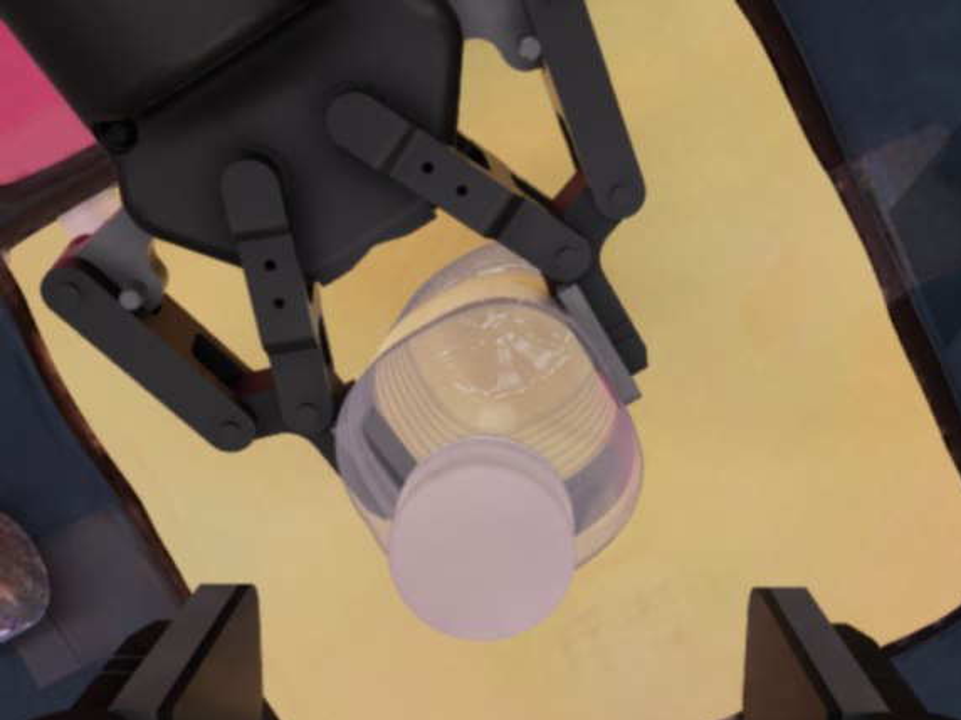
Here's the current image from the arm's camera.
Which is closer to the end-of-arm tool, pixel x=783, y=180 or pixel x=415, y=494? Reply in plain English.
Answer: For pixel x=783, y=180 versus pixel x=415, y=494, the item nearer the tool tip is pixel x=415, y=494.
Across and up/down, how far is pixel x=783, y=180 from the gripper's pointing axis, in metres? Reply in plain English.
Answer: To line the gripper up with pixel x=783, y=180 in its own frame, it should move 0.099 meters right and 0.055 meters up.
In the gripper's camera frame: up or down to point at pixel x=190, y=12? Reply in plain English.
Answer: In the gripper's camera frame, the direction toward pixel x=190, y=12 is up.
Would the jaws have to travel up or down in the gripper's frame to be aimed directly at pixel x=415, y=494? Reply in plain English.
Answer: In the gripper frame, pointing straight at pixel x=415, y=494 requires the gripper to move up.
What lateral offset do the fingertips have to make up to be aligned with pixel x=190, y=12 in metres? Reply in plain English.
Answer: The off-center distance of pixel x=190, y=12 from the gripper centerline is 0.057 meters left.
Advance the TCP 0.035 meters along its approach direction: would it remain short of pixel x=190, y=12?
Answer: Yes
